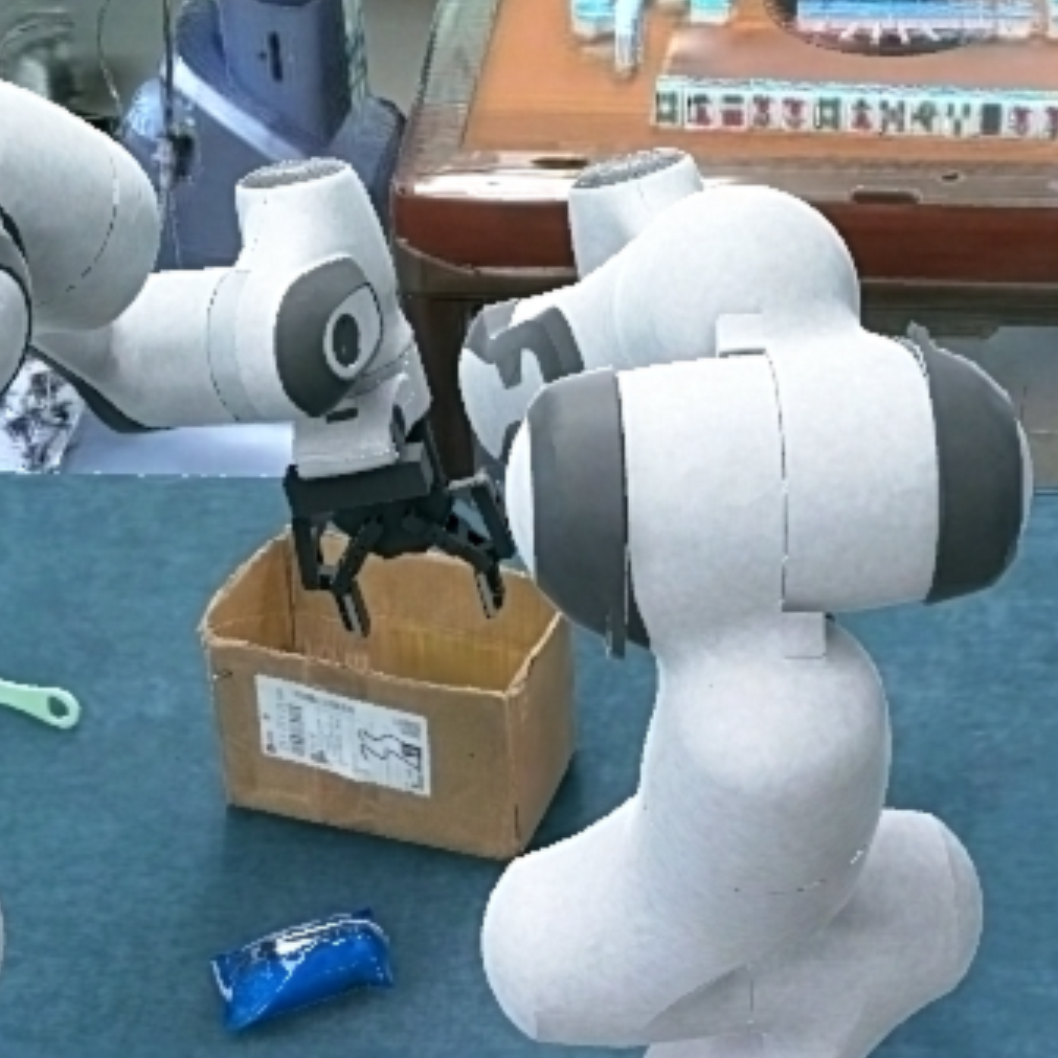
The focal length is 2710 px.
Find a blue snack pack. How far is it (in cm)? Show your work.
Location: (262, 971)
Endpoints: (220, 989), (388, 945)
Size in the image = √((388 − 220)² + (989 − 945)²) = 174 px
Actual size ≈ 11.6 cm
Depth = focal length × actual size ÷ size in the image = 2710 × 11.6 ÷ 174 = 180.7 cm
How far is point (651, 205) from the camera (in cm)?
151.6
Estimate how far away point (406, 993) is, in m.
1.834
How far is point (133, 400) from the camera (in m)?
1.653
